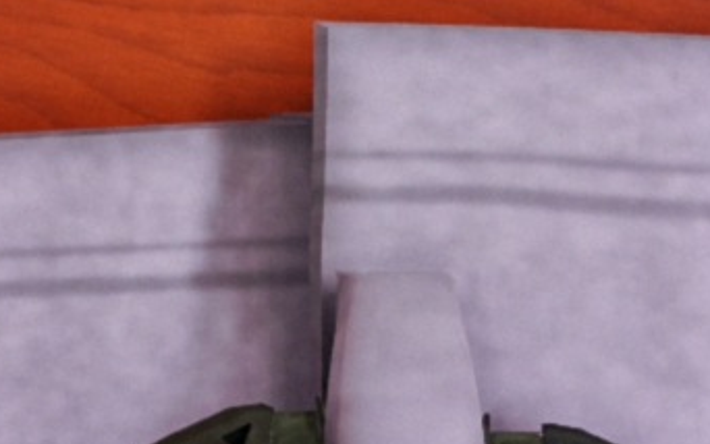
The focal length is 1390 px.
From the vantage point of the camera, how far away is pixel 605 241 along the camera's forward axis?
0.14 m

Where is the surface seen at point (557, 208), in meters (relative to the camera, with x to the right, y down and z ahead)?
(0.020, -0.001, 0.134)

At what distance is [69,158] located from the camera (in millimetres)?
164

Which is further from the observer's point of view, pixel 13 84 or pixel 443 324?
pixel 13 84

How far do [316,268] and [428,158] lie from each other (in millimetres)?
15

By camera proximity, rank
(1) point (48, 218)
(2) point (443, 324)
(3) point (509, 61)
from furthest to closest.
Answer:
1. (1) point (48, 218)
2. (3) point (509, 61)
3. (2) point (443, 324)

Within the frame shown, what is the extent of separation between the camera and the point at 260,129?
162 millimetres

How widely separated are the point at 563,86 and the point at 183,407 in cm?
5.7

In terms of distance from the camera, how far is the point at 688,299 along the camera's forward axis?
0.14 metres

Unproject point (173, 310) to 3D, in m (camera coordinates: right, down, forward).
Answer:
(-0.021, 0.010, 0.161)

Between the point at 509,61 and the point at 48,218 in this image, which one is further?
the point at 48,218

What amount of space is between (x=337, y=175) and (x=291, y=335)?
0.107 ft

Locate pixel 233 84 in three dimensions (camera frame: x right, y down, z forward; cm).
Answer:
(-1.5, -1.7, 16.7)

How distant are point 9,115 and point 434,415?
0.275 ft

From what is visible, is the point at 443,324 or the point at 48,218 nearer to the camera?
the point at 443,324

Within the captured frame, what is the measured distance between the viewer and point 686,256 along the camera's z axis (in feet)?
0.45

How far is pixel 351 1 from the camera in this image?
0.546 ft

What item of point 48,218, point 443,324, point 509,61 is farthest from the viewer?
point 48,218

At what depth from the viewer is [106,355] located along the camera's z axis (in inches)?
6.34

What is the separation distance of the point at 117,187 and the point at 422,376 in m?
0.07

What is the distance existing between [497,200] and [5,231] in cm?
6.4

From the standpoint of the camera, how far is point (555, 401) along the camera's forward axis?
0.13 metres

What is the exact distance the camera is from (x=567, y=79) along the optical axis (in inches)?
5.44
